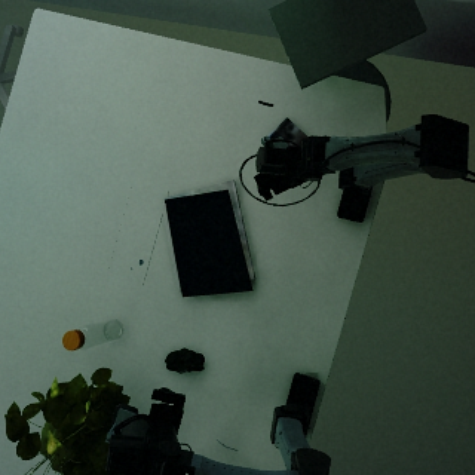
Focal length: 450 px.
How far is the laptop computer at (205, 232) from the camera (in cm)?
127.0
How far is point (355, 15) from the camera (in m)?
1.105
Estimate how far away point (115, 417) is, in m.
0.888
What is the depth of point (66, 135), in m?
1.408
